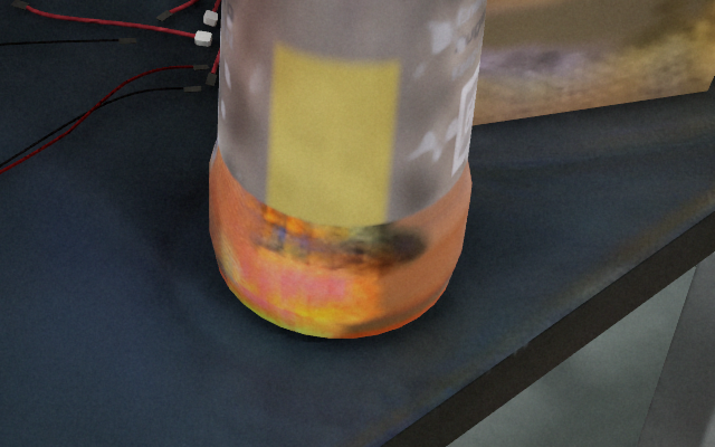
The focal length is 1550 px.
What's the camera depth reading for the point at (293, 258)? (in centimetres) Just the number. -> 36.0
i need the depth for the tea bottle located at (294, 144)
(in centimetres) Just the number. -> 33.7
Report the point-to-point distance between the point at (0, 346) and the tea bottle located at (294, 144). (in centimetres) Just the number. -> 9.6
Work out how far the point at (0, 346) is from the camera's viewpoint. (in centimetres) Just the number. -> 37.7
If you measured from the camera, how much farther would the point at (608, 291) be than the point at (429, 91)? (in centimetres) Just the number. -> 7.9
